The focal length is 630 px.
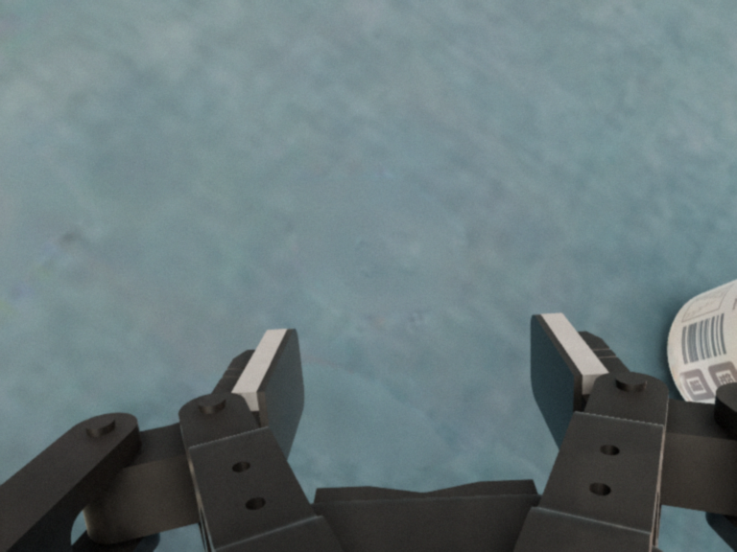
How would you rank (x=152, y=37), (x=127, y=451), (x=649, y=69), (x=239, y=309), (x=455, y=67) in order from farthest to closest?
(x=649, y=69)
(x=455, y=67)
(x=152, y=37)
(x=239, y=309)
(x=127, y=451)

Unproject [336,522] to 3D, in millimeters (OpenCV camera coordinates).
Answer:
(-4, 32, 81)

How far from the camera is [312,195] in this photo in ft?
0.91

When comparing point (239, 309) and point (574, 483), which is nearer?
point (574, 483)

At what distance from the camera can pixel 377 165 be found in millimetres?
288

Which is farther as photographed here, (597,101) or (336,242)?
(597,101)

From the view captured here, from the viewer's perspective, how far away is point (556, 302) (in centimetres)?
28.3

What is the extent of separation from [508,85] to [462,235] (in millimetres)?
87

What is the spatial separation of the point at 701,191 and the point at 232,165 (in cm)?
23.1

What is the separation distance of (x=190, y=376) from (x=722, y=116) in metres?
0.30

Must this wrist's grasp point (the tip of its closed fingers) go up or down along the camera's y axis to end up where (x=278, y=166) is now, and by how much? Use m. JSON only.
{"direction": "up", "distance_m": 0.070}

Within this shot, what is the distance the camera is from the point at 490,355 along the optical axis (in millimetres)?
270

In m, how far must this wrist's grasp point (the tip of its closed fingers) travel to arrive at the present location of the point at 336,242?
0.13

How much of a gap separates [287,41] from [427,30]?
0.235ft

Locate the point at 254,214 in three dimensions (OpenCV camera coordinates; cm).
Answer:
(-4.9, -2.7, 27.1)

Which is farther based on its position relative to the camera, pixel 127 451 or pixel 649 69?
pixel 649 69

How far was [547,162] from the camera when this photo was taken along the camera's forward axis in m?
0.30

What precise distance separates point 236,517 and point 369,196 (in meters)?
0.22

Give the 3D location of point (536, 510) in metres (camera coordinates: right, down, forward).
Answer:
(0.018, 0.026, 0.068)

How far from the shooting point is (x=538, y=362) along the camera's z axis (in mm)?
147

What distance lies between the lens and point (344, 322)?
0.26m

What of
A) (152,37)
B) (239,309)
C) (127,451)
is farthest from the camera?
(152,37)

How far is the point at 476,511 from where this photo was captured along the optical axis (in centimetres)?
8.2

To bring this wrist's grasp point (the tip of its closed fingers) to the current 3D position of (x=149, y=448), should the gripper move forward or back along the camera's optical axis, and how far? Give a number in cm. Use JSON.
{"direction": "back", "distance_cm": 4.4}

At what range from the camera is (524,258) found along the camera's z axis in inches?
11.30

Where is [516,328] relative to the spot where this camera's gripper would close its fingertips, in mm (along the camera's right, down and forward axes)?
(54, 2, 121)

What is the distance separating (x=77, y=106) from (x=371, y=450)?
0.635 ft
